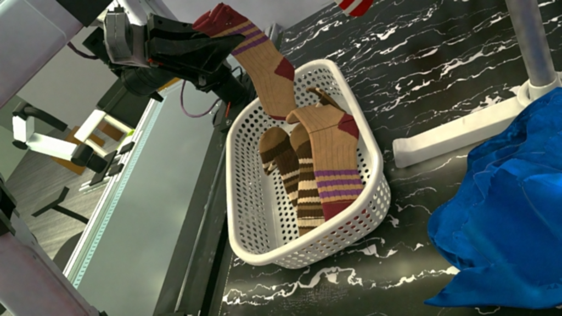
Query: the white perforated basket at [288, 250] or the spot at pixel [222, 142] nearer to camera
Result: The white perforated basket at [288, 250].
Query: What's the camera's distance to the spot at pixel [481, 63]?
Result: 0.540 m.
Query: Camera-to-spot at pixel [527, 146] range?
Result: 0.386 m.
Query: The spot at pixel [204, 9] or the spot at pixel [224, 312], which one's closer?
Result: The spot at pixel [224, 312].
